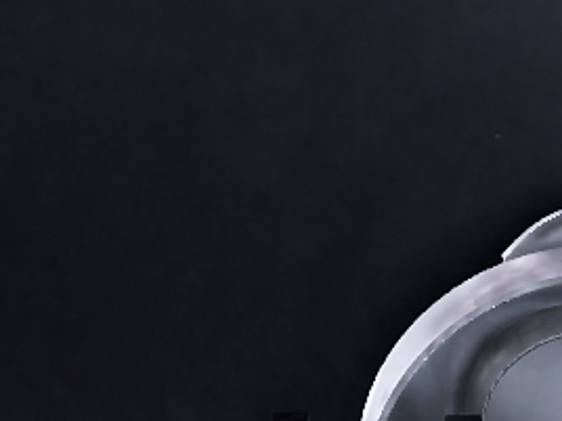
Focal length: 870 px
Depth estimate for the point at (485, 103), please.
15.8 centimeters.
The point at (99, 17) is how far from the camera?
16.0 centimeters.
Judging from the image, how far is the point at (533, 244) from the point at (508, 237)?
1.0 centimeters.
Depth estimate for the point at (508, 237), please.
16.6 centimeters.
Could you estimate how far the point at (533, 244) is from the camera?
15.7 centimeters.
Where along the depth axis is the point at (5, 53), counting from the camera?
16.4 centimeters.
